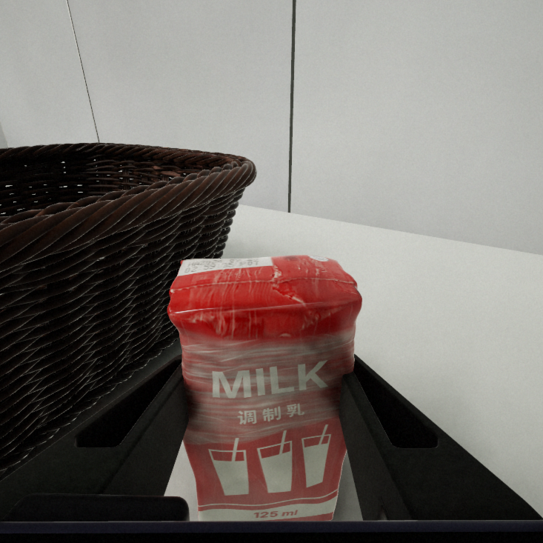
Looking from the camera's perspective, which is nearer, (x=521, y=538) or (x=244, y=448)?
(x=521, y=538)

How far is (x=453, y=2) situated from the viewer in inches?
11.44

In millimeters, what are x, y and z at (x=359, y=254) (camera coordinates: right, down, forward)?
(89, -17, 327)

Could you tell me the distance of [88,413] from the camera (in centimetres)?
15.8

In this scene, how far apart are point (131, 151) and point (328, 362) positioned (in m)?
0.237

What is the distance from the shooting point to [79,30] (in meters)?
0.528

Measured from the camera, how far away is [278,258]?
3.54 inches

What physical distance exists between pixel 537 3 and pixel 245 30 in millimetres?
293

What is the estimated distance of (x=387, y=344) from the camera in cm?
20.3

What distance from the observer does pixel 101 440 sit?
65mm

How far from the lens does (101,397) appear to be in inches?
6.45

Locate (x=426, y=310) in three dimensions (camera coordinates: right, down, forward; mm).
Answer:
(114, 28, 237)

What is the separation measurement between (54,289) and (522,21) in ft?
1.295

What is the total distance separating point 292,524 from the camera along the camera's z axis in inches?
1.10

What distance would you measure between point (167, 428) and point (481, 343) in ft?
0.667

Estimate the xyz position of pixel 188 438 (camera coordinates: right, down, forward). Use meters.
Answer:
(-0.023, 0.047, 0.092)

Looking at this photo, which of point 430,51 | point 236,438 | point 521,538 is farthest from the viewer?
point 430,51

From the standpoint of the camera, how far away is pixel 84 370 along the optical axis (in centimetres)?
14.5

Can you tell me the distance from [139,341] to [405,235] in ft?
1.026

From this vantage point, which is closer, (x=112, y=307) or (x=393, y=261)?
(x=112, y=307)

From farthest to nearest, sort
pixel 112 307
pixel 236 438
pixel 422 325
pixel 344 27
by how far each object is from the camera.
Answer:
pixel 344 27
pixel 422 325
pixel 112 307
pixel 236 438

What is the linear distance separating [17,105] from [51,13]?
0.875 ft
